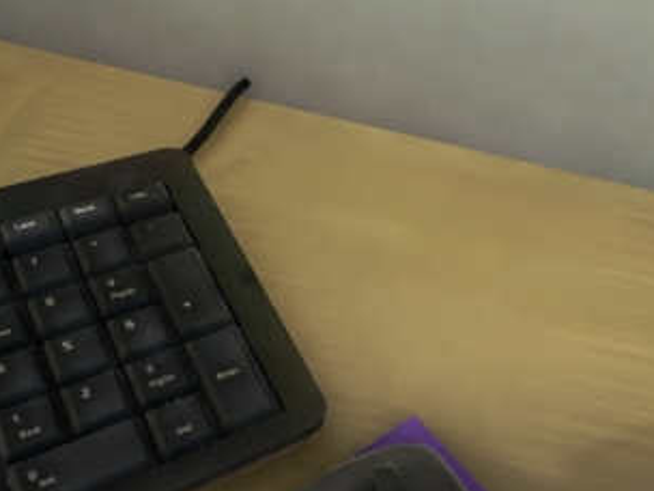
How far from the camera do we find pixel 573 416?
259mm

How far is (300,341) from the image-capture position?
11.33 inches

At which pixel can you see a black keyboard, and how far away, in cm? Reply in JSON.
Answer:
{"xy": [93, 313], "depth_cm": 26.8}

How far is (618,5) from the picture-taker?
0.303 meters

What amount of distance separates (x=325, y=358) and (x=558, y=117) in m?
0.168

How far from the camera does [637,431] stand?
0.253m

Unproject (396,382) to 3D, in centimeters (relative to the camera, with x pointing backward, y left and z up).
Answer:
(-27.3, -2.7, -5.1)

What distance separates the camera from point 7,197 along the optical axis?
303 mm

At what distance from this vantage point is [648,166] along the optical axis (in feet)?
1.148

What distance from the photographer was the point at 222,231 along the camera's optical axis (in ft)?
0.968

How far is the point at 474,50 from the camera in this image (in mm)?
343

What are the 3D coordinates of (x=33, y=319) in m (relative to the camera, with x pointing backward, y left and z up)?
(-0.268, 0.092, -0.025)

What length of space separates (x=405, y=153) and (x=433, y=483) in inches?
7.69
